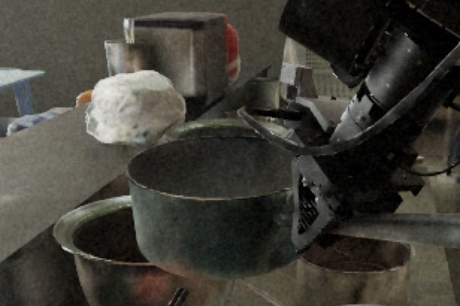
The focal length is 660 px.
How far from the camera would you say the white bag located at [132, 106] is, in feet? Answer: Maybe 4.4ft.
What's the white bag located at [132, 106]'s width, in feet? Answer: 0.7ft
